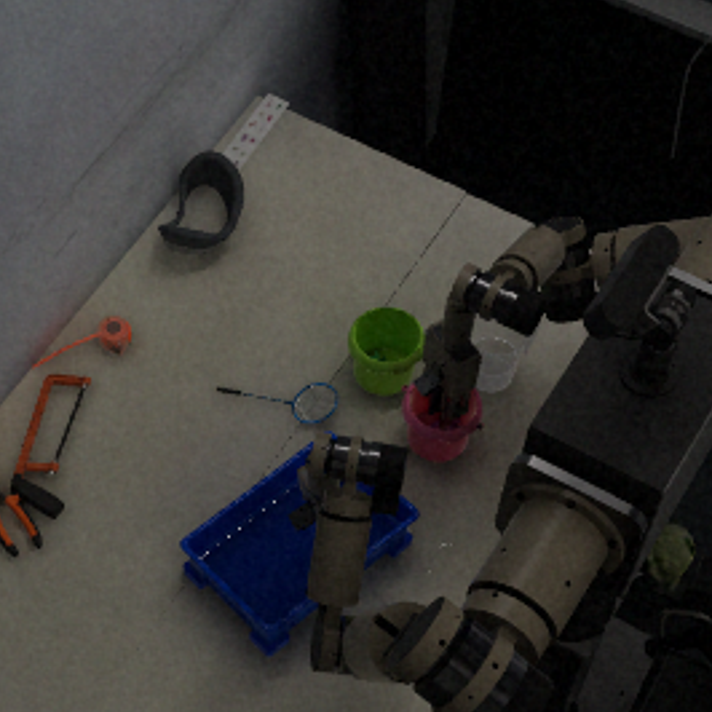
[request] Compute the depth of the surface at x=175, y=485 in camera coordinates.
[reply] The surface at x=175, y=485 sits about 271 centimetres away.
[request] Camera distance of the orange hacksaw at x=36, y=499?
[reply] Around 265 centimetres.
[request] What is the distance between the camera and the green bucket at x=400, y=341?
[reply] Around 286 centimetres.
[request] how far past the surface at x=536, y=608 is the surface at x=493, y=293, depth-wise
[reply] The surface at x=493, y=293 sits 33 centimetres further back.
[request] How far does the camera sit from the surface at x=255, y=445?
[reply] 276 centimetres, roughly.
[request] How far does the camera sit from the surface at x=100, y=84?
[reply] It's 264 centimetres away.
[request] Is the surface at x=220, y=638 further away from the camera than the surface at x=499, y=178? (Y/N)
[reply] N.
